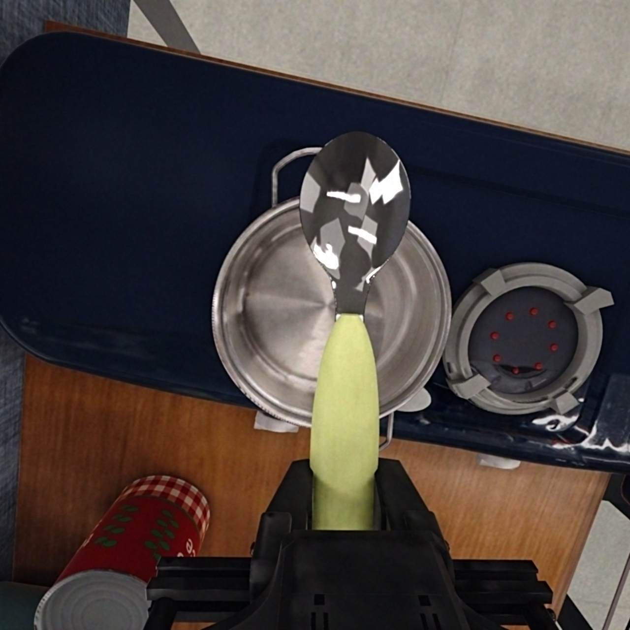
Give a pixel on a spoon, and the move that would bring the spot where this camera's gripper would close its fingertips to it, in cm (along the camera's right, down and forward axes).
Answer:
(361, 229), offset (0.5, -9.0, -2.0)

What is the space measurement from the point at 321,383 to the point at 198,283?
0.105 m

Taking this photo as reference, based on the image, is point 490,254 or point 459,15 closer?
point 490,254

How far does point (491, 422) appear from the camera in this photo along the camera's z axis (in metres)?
0.222

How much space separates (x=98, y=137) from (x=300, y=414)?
161 mm

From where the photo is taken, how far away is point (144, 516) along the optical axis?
0.755 feet

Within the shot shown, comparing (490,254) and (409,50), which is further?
(409,50)

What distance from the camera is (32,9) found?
8.34 inches

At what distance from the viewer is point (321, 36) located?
84.7cm

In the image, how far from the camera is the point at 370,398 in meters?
0.123

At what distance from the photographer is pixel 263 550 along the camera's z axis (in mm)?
95

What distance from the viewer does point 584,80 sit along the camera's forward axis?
2.862ft

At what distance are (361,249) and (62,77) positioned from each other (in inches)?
6.60

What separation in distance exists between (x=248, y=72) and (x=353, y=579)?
20.2 cm

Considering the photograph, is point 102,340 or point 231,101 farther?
point 102,340

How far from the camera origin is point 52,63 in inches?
7.08

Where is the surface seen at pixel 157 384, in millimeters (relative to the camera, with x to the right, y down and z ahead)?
(-85, 38, 213)

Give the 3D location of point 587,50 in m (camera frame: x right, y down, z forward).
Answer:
(0.596, -0.579, 0.861)
